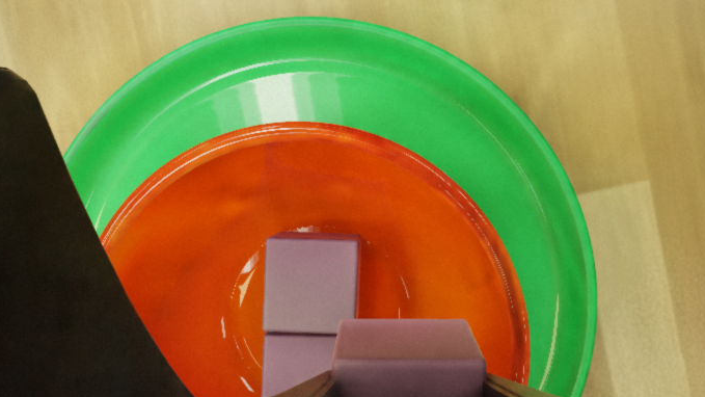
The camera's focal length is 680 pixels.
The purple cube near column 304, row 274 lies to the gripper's left.
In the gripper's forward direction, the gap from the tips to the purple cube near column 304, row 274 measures 5.3 centimetres.
